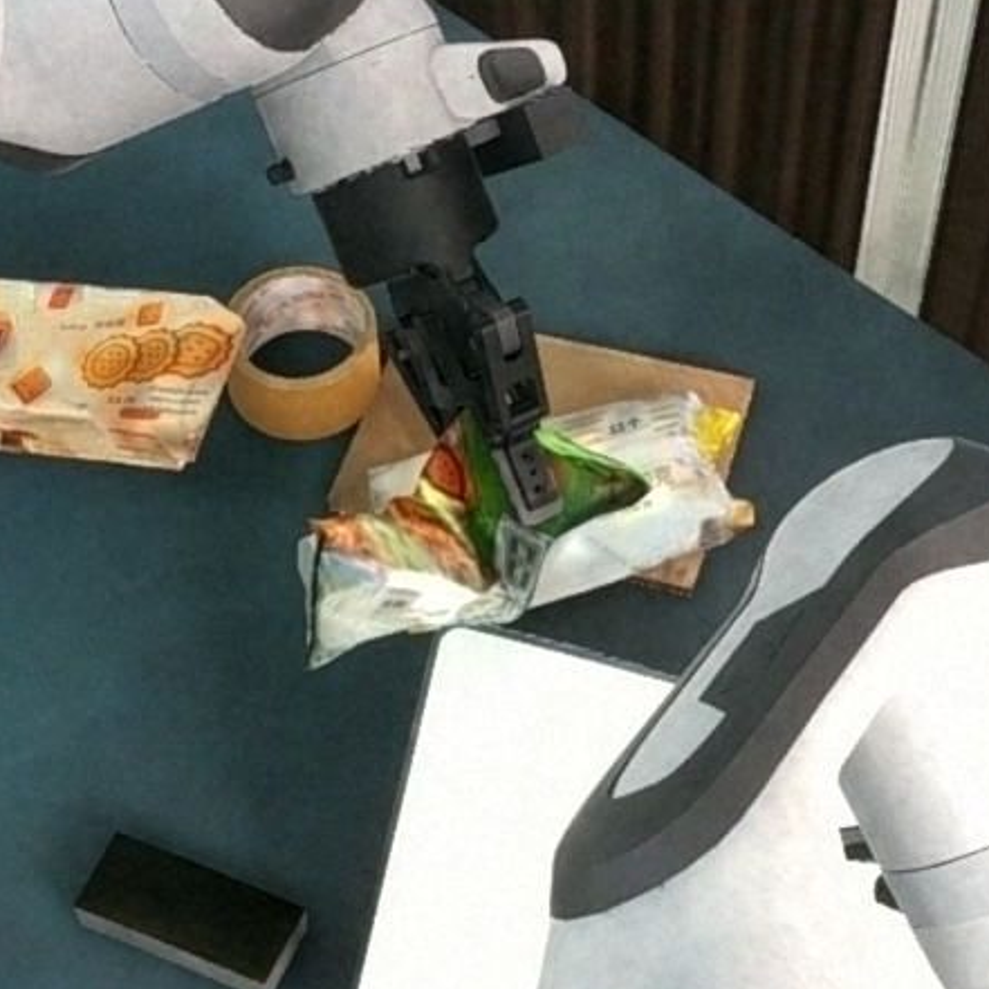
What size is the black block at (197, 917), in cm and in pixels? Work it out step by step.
Actual size ≈ 11.3 cm
Edges: (92, 873), (291, 956)
Apparent size = √((291 − 92)² + (956 − 873)²) = 216 px
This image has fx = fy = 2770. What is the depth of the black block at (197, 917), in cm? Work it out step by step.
Distance from the camera = focal length × actual size ÷ apparent size = 2770 × 11.3 ÷ 216 = 144.9 cm
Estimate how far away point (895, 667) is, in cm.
76.4
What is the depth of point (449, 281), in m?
1.218
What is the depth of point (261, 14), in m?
1.109
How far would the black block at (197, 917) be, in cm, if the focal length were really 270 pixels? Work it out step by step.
Distance from the camera = focal length × actual size ÷ apparent size = 270 × 11.3 ÷ 216 = 14.1 cm
